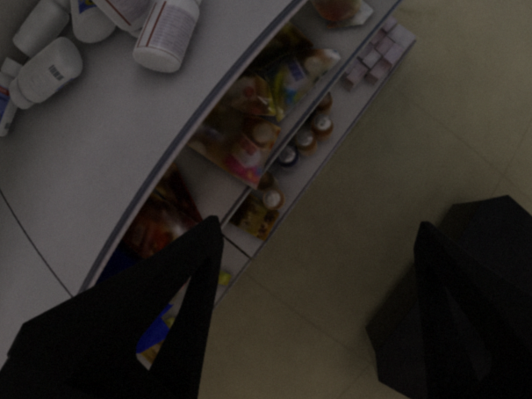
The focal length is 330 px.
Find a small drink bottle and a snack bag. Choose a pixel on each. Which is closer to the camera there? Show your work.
Small drink bottle: at (325, 127), depth ~ 85.4 cm
Snack bag: at (232, 129), depth ~ 59.3 cm
Depths: 59.3 < 85.4
Answer: snack bag
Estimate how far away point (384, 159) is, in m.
1.054
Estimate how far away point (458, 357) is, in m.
0.083
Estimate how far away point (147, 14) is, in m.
0.261
